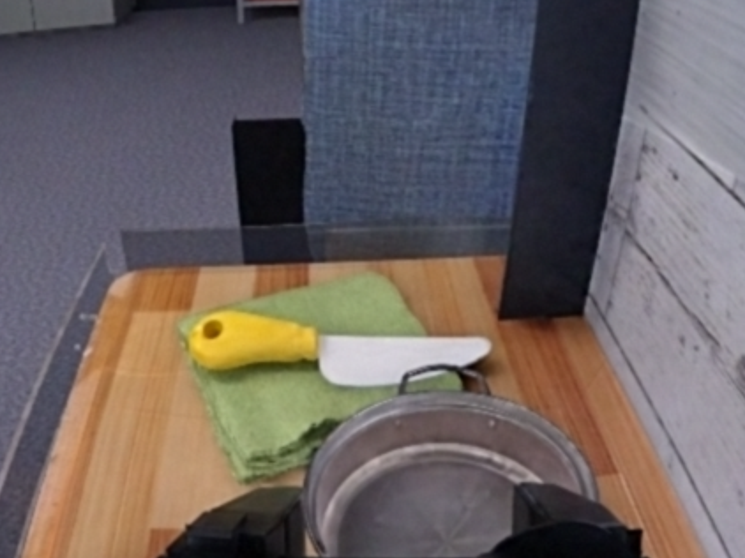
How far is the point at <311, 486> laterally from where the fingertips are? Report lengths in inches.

1.2 left

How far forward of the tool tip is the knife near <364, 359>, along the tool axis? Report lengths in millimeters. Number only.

126

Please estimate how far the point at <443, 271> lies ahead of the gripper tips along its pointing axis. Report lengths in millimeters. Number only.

207

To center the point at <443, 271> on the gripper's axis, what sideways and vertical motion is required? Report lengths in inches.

0.8 right; 3.0 up

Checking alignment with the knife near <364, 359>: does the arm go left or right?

left

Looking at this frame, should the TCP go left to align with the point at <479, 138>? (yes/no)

no

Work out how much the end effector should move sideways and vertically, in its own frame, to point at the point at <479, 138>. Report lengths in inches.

1.6 right; 5.9 up

